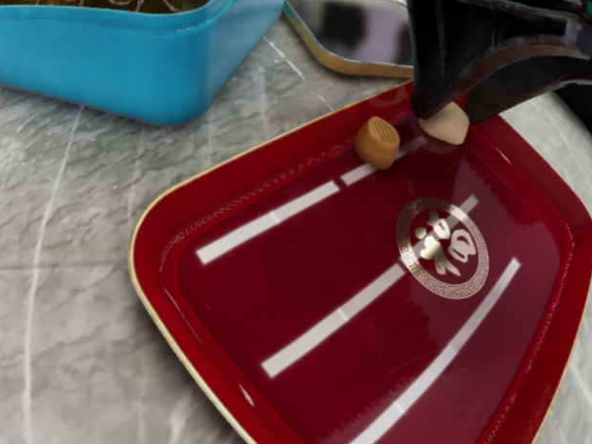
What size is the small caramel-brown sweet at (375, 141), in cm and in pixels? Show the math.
True span ≈ 2.3 cm
Endpoints: (357, 132), (397, 152)
Span in the image = √((397 − 357)² + (152 − 132)²) = 45 px
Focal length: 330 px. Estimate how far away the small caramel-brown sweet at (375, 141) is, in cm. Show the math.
Distance = focal length × true span ÷ span in the image = 330 × 2.3 ÷ 45 = 16.9 cm
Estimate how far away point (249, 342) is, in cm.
10.7
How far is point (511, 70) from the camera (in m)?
0.16
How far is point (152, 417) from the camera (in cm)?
8.8
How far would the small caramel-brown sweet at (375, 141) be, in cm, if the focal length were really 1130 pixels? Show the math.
Distance = focal length × true span ÷ span in the image = 1130 × 2.3 ÷ 45 = 57.8 cm
